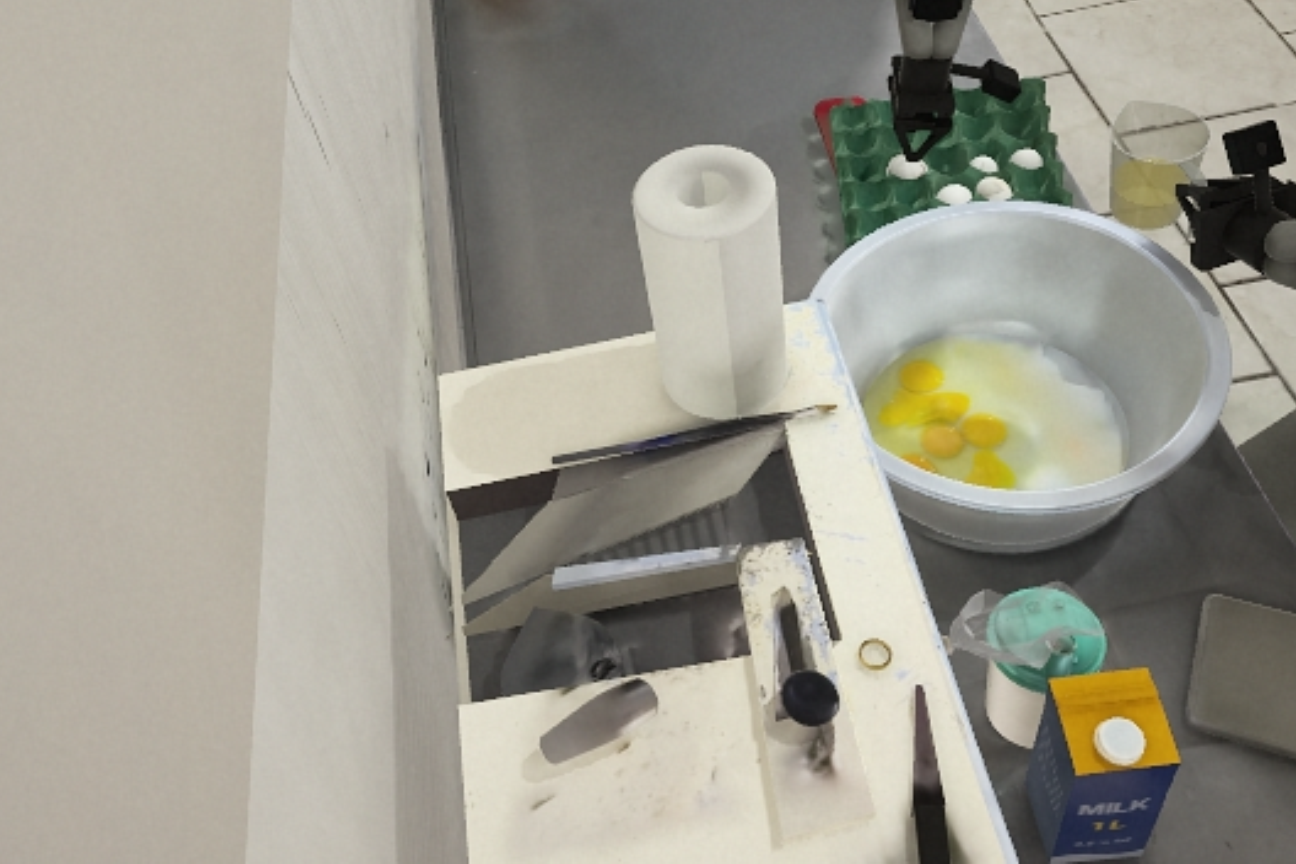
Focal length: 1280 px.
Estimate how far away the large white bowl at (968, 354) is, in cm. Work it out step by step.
Physical size ≈ 37.3 cm
Edge pixels: (971, 201), (1104, 520)
Apparent size = √((1104 − 971)² + (520 − 201)²) = 346 px
Depth = focal length × physical size / apparent size = 1280 × 37.3 / 346 = 138.0 cm
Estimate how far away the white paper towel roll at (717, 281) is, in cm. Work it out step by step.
Physical size ≈ 9.7 cm
Edge pixels: (645, 286), (780, 278)
Apparent size = √((780 − 645)² + (286 − 278)²) = 135 px
Depth = focal length × physical size / apparent size = 1280 × 9.7 / 135 = 92.0 cm
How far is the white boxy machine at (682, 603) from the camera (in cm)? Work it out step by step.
Physical size ≈ 33.7 cm
Edge pixels: (454, 626), (920, 580)
Apparent size = √((920 − 454)² + (626 − 580)²) = 468 px
Depth = focal length × physical size / apparent size = 1280 × 33.7 / 468 = 92.2 cm
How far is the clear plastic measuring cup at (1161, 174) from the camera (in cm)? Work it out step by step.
Physical size ≈ 13.3 cm
Edge pixels: (1161, 103), (1161, 228)
Apparent size = 228 − 103 = 125 px
Depth = focal length × physical size / apparent size = 1280 × 13.3 / 125 = 136.2 cm
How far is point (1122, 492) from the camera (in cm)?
114.4
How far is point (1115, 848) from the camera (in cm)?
107.2
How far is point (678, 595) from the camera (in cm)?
96.2
